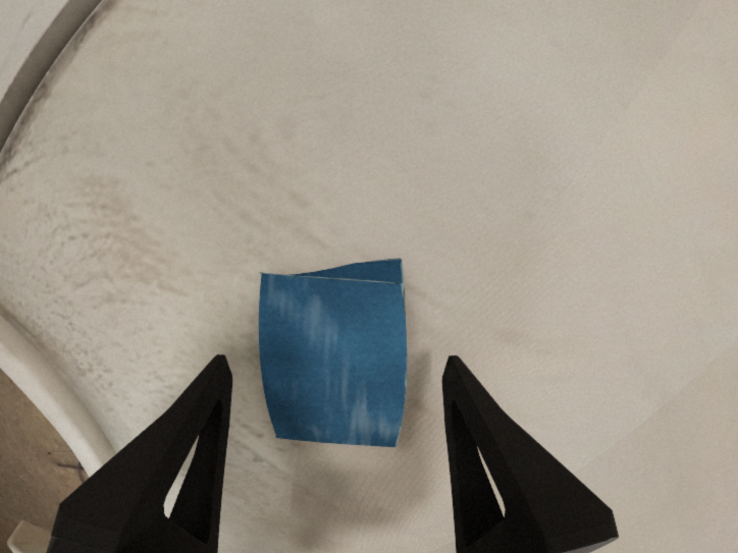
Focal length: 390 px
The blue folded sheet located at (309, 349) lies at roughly 5.4in from the camera.
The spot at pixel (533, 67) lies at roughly 5.0in from the camera.
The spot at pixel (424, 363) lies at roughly 6.1in from the camera.
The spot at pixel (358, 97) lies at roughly 4.9in from the camera.
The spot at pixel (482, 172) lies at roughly 5.4in from the camera.
